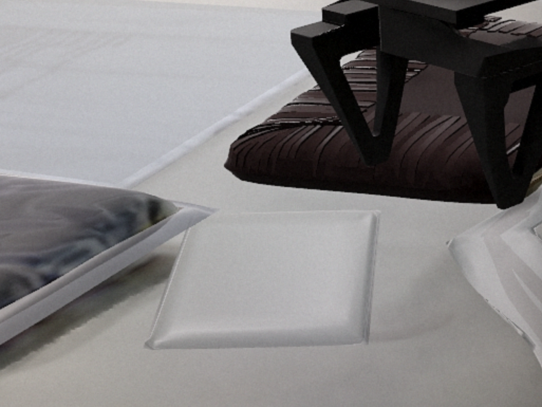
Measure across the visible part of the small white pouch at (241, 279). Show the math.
True size: about 9.9 cm
Endpoints: (166, 281), (374, 277)
Size in the image = sqrt((374 - 166)^2 + (281 - 277)^2) = 208 px
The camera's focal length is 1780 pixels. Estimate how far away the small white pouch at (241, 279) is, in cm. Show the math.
Distance from the camera = focal length * true size / size in the image = 1780 * 9.9 / 208 = 84.7 cm
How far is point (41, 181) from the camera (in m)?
0.916
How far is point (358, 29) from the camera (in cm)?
86.4
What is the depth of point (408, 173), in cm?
91.6
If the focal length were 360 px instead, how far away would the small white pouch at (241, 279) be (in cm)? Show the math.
Distance from the camera = focal length * true size / size in the image = 360 * 9.9 / 208 = 17.1 cm
